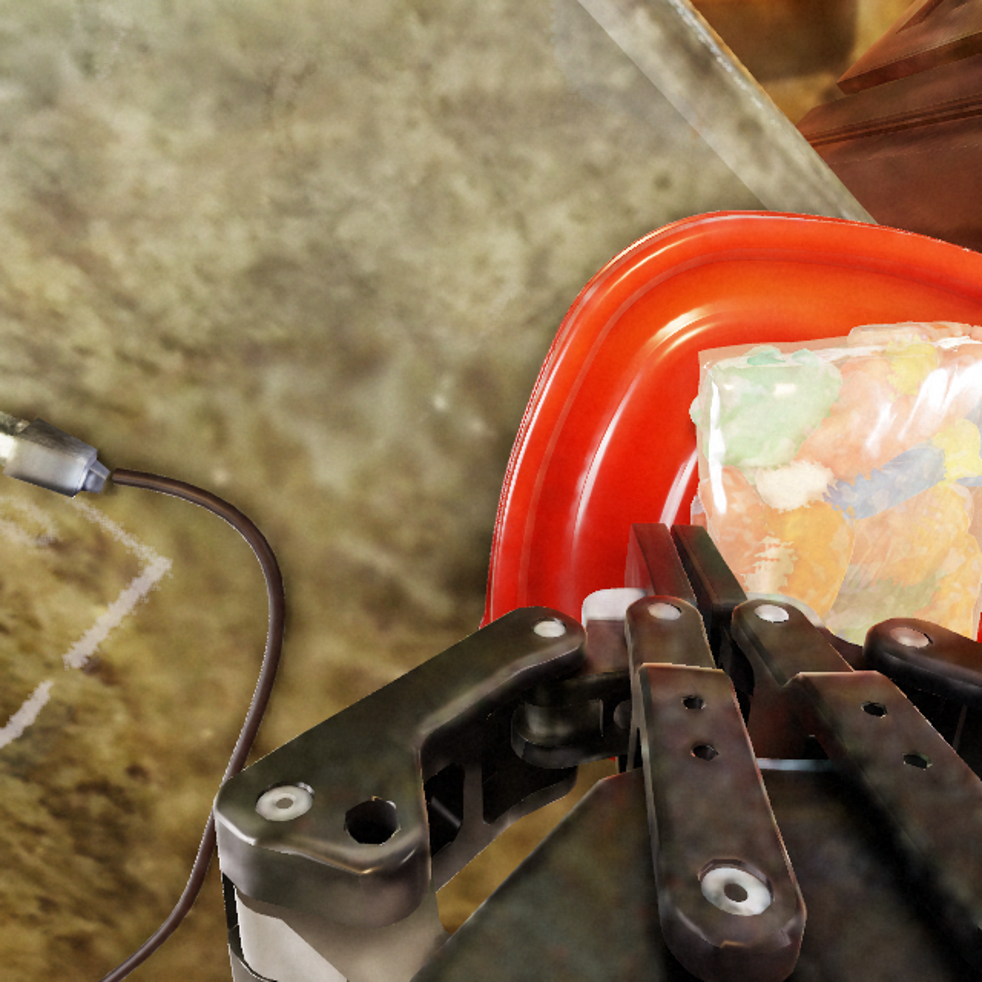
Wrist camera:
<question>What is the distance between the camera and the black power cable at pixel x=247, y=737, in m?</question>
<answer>0.235m</answer>
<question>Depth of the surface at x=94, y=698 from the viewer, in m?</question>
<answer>0.238m</answer>
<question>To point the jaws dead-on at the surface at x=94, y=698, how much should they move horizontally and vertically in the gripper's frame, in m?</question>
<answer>0.157m left and 0.068m down</answer>
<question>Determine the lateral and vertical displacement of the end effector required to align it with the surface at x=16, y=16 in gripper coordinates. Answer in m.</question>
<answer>0.145m left and 0.112m up</answer>
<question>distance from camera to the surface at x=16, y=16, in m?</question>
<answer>0.179m</answer>
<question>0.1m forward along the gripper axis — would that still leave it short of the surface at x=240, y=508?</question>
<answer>no</answer>
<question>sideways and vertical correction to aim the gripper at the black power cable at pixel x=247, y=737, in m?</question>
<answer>0.110m left and 0.077m down</answer>
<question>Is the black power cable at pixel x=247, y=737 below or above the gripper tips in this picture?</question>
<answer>below</answer>
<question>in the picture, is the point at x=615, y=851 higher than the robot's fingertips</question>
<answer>no</answer>
